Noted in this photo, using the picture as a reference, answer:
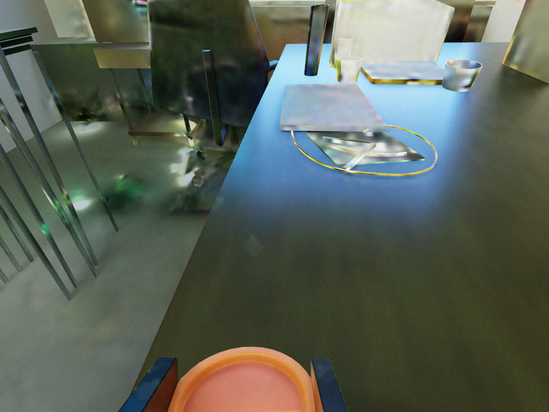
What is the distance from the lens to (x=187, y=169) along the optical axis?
6.585 feet

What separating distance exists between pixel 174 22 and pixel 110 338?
1.13m

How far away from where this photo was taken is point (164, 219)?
5.220 ft

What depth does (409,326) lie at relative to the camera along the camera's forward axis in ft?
0.93

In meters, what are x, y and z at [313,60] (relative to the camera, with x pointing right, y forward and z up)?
(0.119, 0.951, 0.441)

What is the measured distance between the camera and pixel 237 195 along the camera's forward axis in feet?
1.50

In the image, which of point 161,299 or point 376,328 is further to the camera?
point 161,299

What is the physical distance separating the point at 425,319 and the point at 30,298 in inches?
56.87

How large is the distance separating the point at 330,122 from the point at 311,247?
347 mm

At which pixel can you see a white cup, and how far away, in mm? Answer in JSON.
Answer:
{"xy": [348, 67], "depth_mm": 888}

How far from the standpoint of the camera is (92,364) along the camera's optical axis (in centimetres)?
100.1

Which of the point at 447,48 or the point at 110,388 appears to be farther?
the point at 447,48

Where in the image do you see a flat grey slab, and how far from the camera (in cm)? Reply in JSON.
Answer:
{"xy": [332, 115], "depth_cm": 66.6}

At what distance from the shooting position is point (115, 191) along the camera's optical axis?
1812 mm

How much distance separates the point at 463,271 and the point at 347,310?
0.459 feet

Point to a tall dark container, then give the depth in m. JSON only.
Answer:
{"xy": [314, 51], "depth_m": 0.935}

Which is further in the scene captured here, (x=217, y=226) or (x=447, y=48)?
(x=447, y=48)

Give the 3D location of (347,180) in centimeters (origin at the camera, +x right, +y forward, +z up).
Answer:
(11.3, 48.6, 4.0)

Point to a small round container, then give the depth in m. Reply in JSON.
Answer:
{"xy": [469, 71], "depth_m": 0.793}

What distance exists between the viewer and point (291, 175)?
19.75 inches

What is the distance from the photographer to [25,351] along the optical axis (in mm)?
1040
